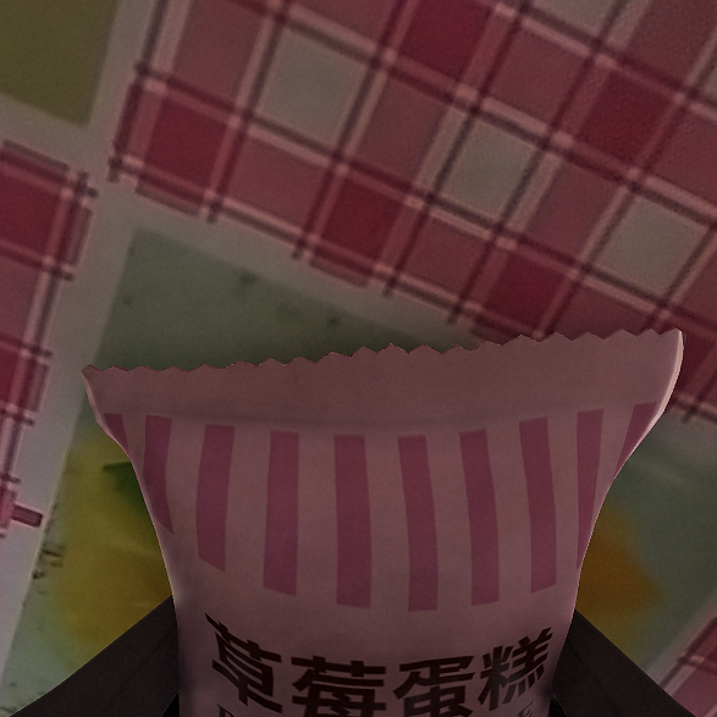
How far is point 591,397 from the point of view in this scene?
79mm

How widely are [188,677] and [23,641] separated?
7.4 cm

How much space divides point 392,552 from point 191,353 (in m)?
0.05

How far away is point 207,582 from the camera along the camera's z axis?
75mm

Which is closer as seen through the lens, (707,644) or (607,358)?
(607,358)

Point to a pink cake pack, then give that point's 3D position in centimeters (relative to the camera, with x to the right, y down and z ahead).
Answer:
(296,590), at (-0.6, 2.4, 7.2)

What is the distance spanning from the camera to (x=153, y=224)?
0.340 feet

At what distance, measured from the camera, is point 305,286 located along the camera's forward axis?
0.11 metres

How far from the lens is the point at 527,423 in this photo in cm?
7.9

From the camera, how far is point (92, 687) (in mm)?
74

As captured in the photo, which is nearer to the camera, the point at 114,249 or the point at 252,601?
the point at 252,601

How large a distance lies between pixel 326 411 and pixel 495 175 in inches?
1.74

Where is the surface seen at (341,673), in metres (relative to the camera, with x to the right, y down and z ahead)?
(-0.002, 0.033, 0.073)

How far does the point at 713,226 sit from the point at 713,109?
16 millimetres

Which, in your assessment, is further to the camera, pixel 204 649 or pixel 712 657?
pixel 712 657

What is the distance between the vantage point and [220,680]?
7.9cm

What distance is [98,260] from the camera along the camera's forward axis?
0.347 ft

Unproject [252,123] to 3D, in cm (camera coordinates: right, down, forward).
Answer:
(-1.5, -3.2, 9.8)
